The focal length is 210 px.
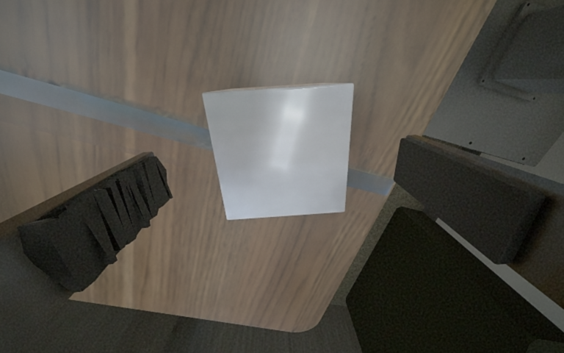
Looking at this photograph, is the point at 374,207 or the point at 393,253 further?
the point at 393,253

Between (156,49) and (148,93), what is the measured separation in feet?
0.096

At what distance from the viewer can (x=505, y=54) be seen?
532 millimetres

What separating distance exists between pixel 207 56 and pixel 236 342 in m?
1.460

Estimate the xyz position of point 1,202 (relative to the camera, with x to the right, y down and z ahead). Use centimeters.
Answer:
(-23.7, 2.2, 17.9)

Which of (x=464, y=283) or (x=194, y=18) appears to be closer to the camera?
(x=194, y=18)

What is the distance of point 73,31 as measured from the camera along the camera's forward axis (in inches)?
5.23

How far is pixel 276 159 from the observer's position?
10.2cm

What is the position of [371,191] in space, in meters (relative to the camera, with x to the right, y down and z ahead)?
(0.080, 0.013, 0.187)

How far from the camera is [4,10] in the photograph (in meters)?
0.127

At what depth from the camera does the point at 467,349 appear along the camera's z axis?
28.89 inches

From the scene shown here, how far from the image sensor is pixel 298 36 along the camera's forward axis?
138 mm

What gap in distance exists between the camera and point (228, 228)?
197mm

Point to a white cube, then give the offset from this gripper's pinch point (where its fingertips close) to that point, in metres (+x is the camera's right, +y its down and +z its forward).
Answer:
(281,170), offset (0.000, 0.001, 0.017)

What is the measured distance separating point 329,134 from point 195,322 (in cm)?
150.0

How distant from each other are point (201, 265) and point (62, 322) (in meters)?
1.442

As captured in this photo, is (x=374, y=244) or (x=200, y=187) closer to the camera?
(x=200, y=187)

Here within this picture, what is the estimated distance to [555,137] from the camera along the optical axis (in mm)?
647
